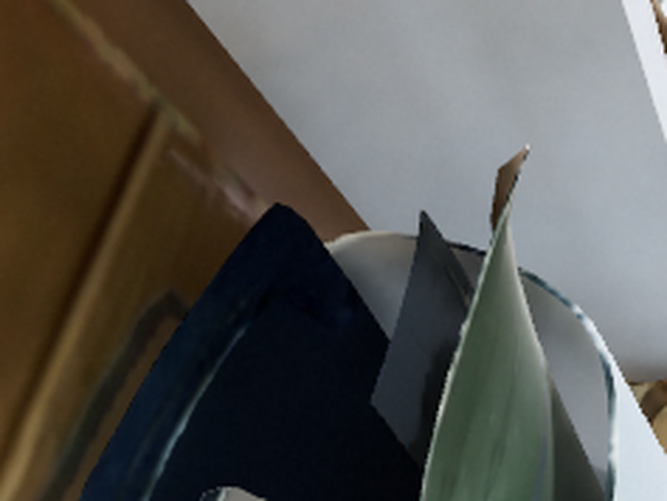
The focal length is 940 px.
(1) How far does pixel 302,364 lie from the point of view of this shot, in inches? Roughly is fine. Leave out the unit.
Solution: 13
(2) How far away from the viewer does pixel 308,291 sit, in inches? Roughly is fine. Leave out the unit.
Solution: 13
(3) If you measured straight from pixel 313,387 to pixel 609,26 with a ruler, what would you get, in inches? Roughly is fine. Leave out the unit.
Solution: 6
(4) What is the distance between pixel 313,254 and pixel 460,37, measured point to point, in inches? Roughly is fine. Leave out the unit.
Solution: 3
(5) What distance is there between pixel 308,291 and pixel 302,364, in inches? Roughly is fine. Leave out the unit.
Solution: 1
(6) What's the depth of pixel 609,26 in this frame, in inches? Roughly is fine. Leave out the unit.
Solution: 10
